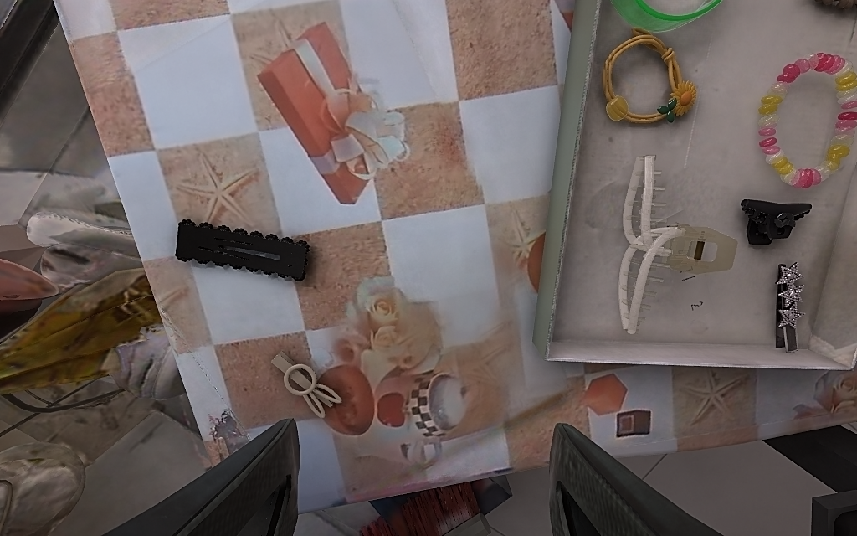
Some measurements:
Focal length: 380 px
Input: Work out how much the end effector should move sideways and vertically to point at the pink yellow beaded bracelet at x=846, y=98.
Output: 265 mm right; 88 mm up
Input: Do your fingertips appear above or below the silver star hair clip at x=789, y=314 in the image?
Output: below
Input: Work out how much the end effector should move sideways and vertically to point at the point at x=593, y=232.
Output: 112 mm right; 6 mm up
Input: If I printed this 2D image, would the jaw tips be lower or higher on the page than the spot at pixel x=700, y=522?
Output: higher
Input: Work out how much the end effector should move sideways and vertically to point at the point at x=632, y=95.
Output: 129 mm right; 90 mm up
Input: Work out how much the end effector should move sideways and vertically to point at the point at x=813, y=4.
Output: 238 mm right; 142 mm up
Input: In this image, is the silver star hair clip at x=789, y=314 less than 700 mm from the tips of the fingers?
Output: yes
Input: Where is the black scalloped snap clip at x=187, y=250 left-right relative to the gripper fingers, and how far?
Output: 153 mm left
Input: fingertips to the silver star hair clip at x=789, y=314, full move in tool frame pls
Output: 255 mm right; 52 mm down; 168 mm forward
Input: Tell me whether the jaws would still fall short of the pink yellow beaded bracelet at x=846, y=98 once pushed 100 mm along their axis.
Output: yes
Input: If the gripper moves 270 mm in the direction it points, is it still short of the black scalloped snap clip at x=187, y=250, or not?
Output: no
